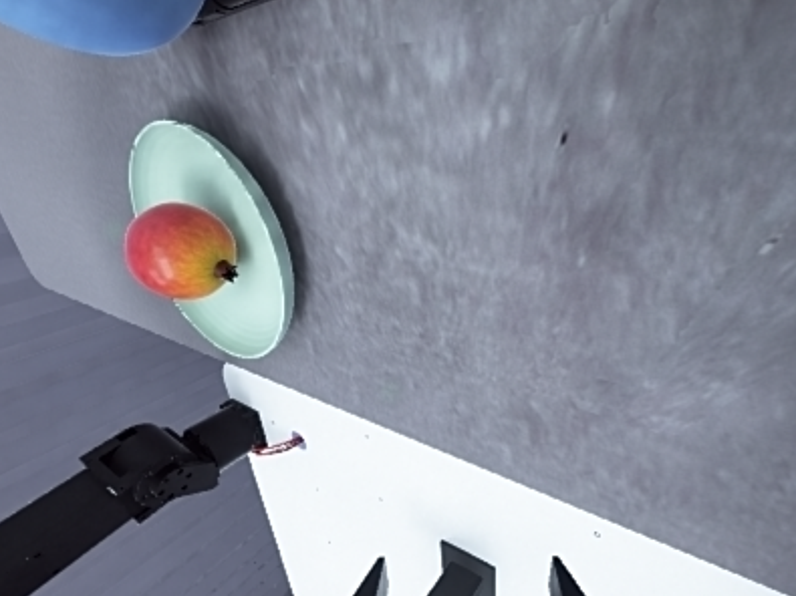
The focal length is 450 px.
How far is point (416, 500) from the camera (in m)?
0.427
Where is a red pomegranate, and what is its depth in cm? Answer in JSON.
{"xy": [162, 240], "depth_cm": 33.4}
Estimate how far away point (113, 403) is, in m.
1.360
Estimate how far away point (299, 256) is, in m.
0.368
